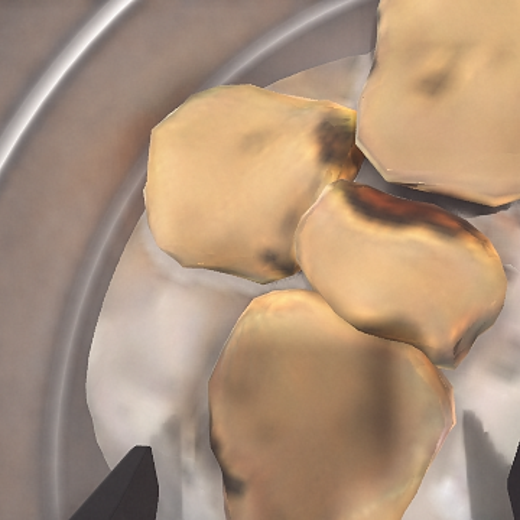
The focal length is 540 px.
vertical offset of point (484,301) from the tool axis in the tool frame in inches? Format: JSON Use signs: + is up.
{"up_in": 0.5}
Sideways, where's point (484,301) compared to the fingertips in inches? Format: JSON Use signs: + is right.
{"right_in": 1.5}
The gripper needs to line up with point (202,432); what side-to-side move does that take in inches? Format: JSON Positive means right.
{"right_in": -1.2}
